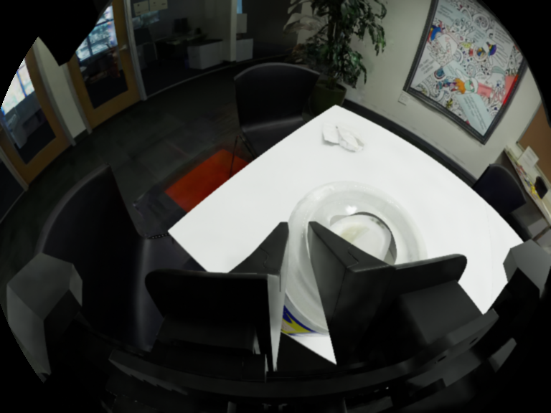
estimated 3D distance, the chair at (268, 117) to the crumpled wipe at (342, 133): 61.3 cm.
estimated 3D distance, the spot at pixel (439, 201) to the spot at pixel (473, 224): 17.1 cm.
estimated 3D distance, the spot at pixel (130, 239) to the spot at pixel (210, 219): 36.1 cm.
estimated 3D distance, the spot at pixel (303, 192) to the spot at pixel (133, 283): 56.4 cm.
the crumpled wipe at (342, 133) camera depth: 54.4 cm.
